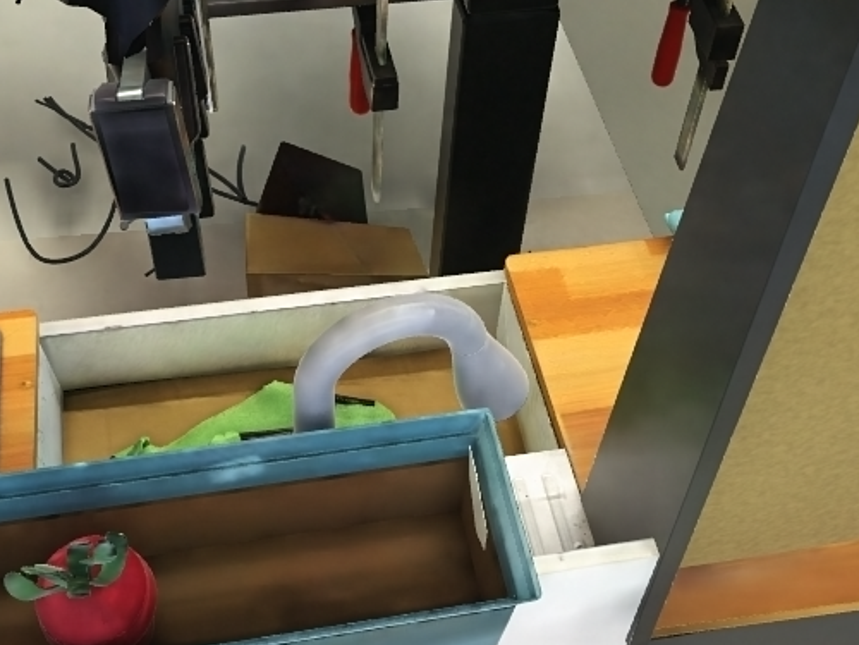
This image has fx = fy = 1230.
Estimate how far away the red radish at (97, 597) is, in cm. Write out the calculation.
True span ≈ 5.1 cm
Edges: (41, 625), (151, 571)
Span in the image = √((151 - 41)² + (625 - 571)²) = 123 px
Distance = focal length · true span / span in the image = 1230 · 5.1 / 123 = 51.0 cm
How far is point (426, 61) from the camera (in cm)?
190.4
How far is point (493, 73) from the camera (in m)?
1.05
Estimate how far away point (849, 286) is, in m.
0.53
